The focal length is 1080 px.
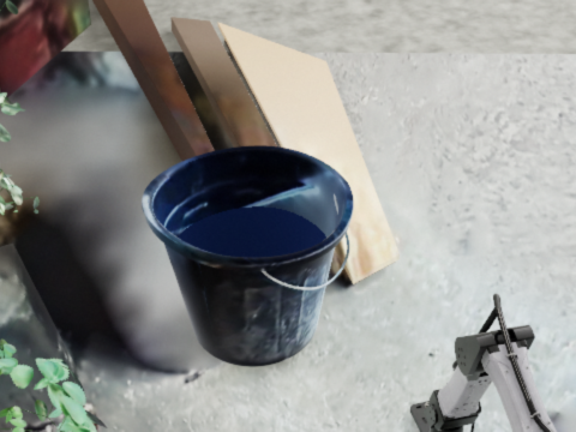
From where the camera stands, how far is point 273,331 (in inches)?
84.88

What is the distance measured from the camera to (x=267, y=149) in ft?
7.416

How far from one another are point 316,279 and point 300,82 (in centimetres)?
108.0

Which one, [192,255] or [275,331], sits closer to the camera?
[192,255]

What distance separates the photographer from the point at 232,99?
2.991 metres

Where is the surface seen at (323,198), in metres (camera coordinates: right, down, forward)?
(0.073, -0.036, 2.227)

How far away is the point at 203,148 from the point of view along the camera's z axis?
272.9cm

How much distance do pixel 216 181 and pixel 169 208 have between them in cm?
12.4

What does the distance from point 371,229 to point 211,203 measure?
1.394 ft

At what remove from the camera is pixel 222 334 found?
85.62 inches

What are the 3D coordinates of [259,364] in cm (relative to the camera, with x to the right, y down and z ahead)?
(-5.8, 30.5, 222.6)

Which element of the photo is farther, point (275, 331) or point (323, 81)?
point (323, 81)

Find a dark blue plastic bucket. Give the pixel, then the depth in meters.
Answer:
(277, 245), 2.376 meters

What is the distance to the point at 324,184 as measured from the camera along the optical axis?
2.210 metres

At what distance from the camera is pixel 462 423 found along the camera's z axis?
194.5cm

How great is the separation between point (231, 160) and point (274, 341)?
0.390 m

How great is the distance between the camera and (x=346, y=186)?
2.150 m

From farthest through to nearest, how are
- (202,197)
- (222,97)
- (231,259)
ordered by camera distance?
(222,97) → (202,197) → (231,259)

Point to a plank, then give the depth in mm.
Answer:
[168, 82], 2992 mm
